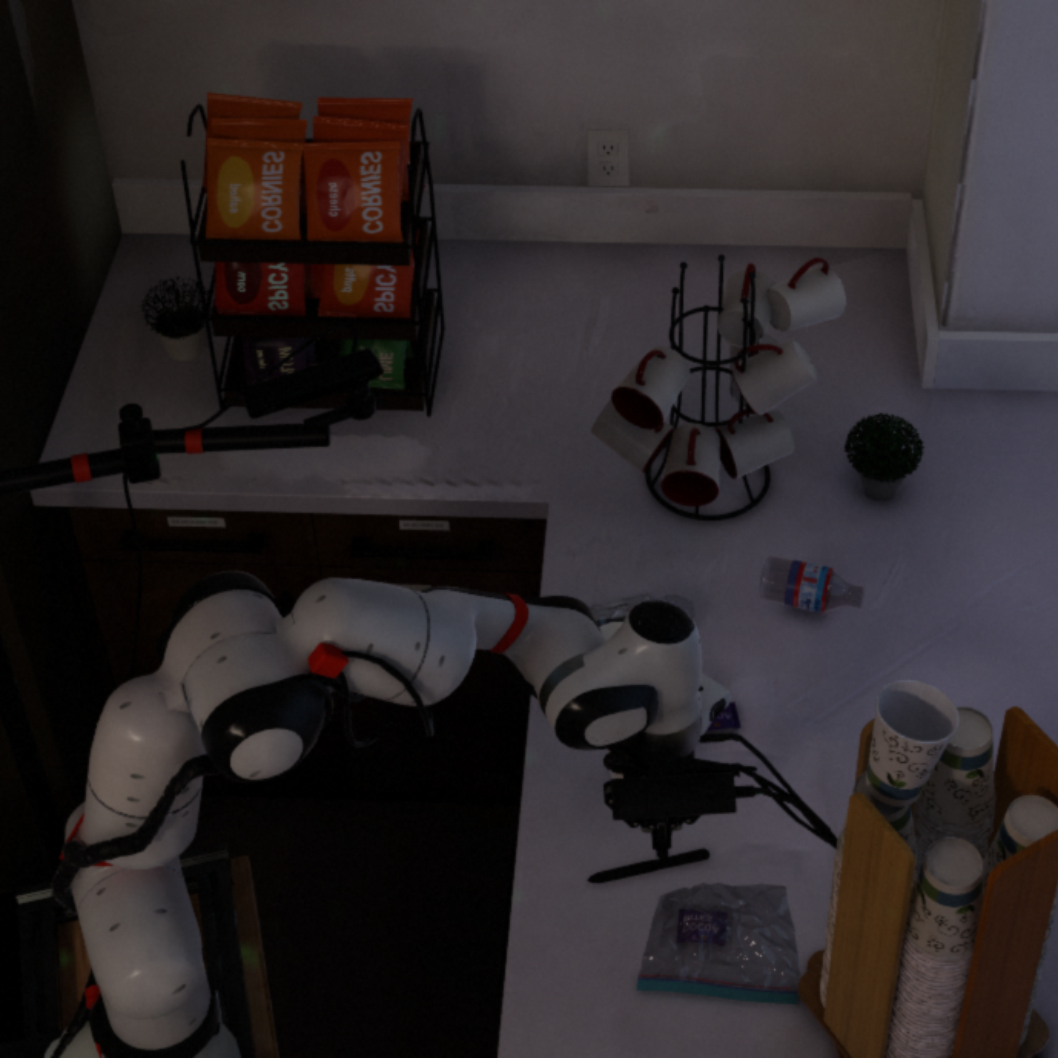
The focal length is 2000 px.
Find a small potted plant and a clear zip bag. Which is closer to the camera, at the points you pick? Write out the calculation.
Small potted plant: pixel (886, 478), depth ≈ 292.8 cm
Clear zip bag: pixel (734, 931), depth ≈ 238.9 cm
Comparison: 238.9 < 292.8
Answer: clear zip bag
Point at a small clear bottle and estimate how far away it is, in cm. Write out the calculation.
Pixel: (777, 588)
Edges: (760, 576), (862, 597)
Span in pixels = √((862 − 760)² + (597 − 576)²) = 104 px
Actual span ≈ 14.4 cm
Depth = focal length × actual span ÷ span in pixels = 2000 × 14.4 ÷ 104 = 276.9 cm
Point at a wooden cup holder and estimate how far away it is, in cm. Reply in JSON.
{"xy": [866, 992], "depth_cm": 216.3}
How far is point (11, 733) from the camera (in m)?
2.71
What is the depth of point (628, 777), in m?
2.24
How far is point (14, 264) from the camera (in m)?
2.93
